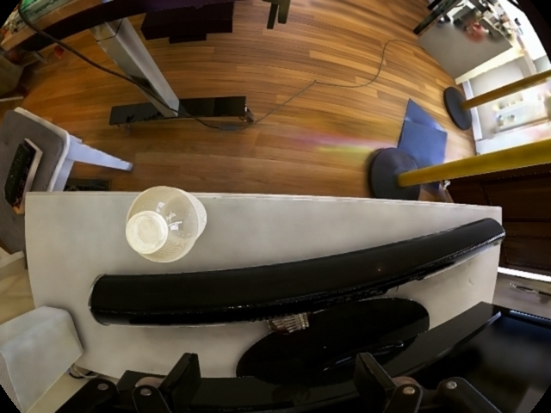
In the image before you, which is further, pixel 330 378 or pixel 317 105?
pixel 317 105

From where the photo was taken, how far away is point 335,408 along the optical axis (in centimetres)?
20.0

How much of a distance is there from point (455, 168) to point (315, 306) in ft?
2.55

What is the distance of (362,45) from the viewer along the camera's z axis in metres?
1.08

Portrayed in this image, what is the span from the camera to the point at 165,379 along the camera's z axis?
70 millimetres

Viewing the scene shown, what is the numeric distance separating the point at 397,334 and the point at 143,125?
1185 millimetres

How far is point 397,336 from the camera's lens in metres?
0.36

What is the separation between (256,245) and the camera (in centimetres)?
32.8

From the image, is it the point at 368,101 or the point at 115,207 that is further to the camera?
the point at 368,101

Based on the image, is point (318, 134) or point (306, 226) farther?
point (318, 134)

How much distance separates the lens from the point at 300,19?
101.8 cm

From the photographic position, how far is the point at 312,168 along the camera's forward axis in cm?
100.3

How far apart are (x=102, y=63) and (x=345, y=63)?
54.54 inches

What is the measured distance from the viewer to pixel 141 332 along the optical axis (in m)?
0.29

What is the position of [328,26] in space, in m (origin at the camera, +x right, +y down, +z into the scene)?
(0.323, -1.102, 1.047)

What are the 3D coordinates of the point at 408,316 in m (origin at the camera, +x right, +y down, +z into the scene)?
(0.270, 0.223, 0.366)

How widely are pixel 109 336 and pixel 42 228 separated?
236mm

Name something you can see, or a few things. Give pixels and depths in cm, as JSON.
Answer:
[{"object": "paperback book", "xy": [38, 154], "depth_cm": 35.0}, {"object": "white chair", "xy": [83, 151], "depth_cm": 50.6}, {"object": "black soundbar", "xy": [171, 297], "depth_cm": 23.6}]
